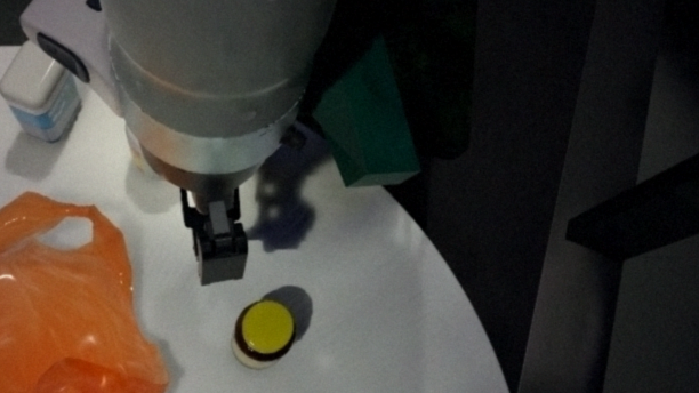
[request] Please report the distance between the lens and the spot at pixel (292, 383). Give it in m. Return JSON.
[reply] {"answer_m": 0.67}
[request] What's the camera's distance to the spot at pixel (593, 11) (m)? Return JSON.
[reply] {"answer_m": 2.19}
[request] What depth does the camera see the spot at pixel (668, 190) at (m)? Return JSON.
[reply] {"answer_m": 1.53}
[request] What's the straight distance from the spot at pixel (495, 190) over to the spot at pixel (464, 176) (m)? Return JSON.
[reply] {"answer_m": 0.09}
